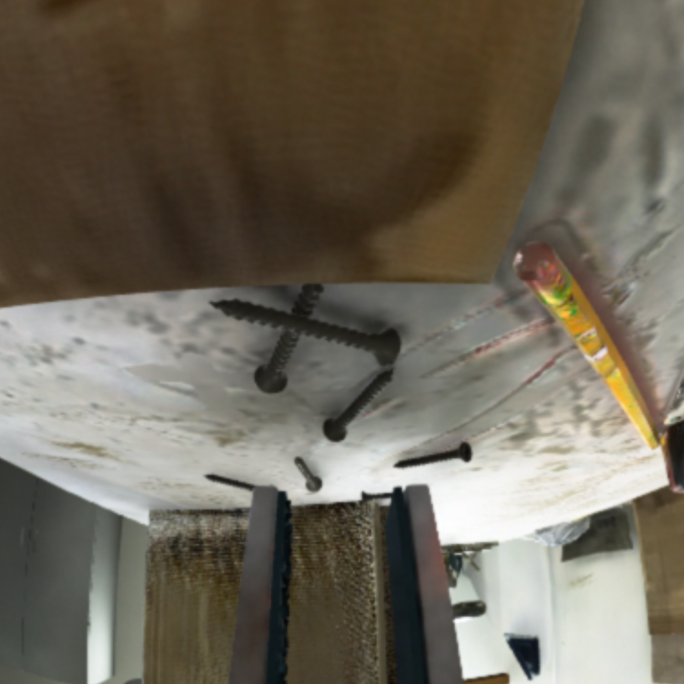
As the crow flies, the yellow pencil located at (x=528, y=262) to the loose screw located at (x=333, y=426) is 7.9 centimetres.
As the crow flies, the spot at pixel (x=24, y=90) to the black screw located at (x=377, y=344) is 7.1 centimetres.
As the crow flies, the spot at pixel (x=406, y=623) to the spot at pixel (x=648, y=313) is 8.7 centimetres.
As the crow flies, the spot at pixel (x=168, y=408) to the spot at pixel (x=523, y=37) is 12.8 centimetres.
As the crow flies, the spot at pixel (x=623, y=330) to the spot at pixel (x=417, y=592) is 7.7 centimetres.
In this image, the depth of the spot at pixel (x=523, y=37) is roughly 2.4 centimetres.
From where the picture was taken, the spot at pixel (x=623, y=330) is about 9.2 centimetres away.
